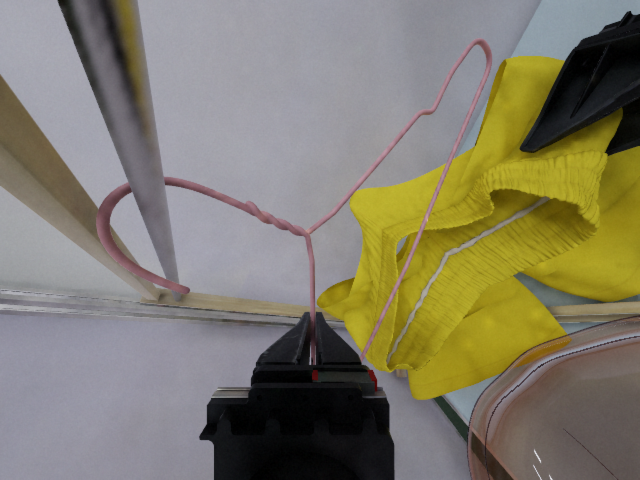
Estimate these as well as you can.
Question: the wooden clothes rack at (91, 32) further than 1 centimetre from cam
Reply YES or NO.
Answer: YES

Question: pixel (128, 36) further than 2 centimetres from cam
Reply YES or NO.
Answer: YES

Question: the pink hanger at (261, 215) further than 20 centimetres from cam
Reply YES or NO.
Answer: NO

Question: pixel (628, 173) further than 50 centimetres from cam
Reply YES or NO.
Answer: NO

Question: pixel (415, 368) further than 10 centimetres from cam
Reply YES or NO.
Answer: YES

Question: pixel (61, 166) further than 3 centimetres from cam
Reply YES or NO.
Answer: YES

